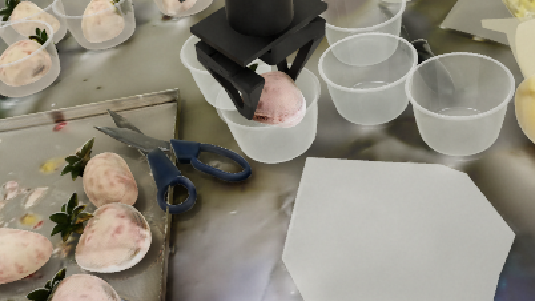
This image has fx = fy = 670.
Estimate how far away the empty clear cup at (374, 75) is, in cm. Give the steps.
True size ≈ 9.4 cm
Opposite edges: (331, 96), (417, 55)
Size in the image = √((417 − 331)² + (96 − 55)²) = 95 px
Depth = focal length × true size / size in the image = 670 × 9.4 / 95 = 66.3 cm
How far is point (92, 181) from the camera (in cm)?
60.5
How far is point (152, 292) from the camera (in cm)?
55.0
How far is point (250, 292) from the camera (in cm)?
54.1
